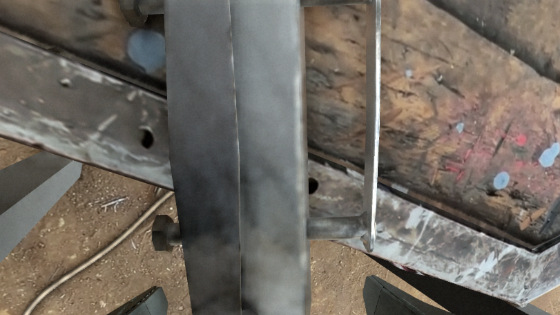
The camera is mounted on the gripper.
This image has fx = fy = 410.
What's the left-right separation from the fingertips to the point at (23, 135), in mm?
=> It comes to 77mm to the left.
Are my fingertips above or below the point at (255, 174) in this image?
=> In the image, the fingertips are below the point at (255, 174).
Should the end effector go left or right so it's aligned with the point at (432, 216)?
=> That's right.
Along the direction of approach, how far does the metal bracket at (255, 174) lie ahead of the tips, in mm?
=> About 9mm along the axis.
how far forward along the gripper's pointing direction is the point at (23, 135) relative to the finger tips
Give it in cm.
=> The point at (23, 135): 3cm.
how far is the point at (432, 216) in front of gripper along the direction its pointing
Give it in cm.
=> Still 4cm.
